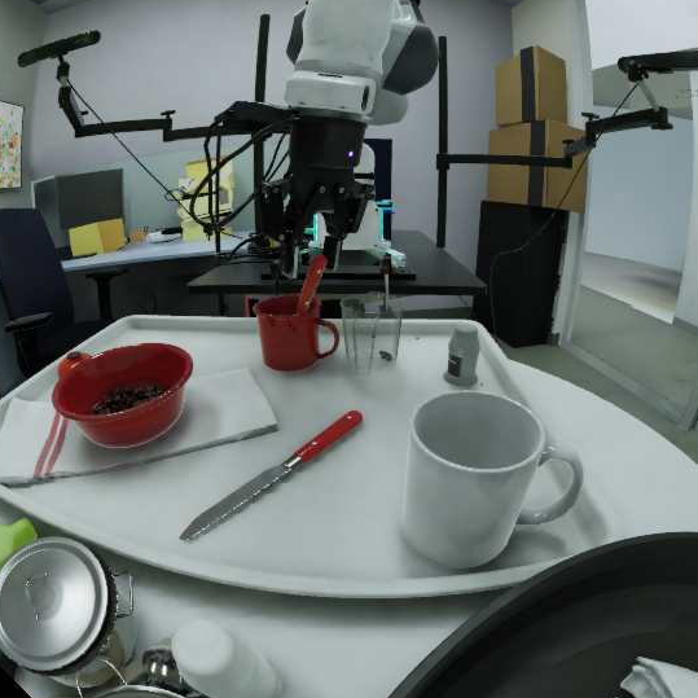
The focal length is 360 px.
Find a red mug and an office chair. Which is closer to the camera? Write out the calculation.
Red mug: at (275, 319), depth ≈ 41.6 cm
Office chair: at (39, 317), depth ≈ 83.6 cm
Comparison: 41.6 < 83.6
Closer to the camera: red mug
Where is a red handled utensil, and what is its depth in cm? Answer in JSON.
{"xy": [314, 277], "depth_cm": 38.9}
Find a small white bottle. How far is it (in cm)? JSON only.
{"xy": [249, 686], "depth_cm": 8.5}
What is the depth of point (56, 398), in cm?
23.4
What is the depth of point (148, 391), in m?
0.345
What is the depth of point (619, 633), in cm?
12.3
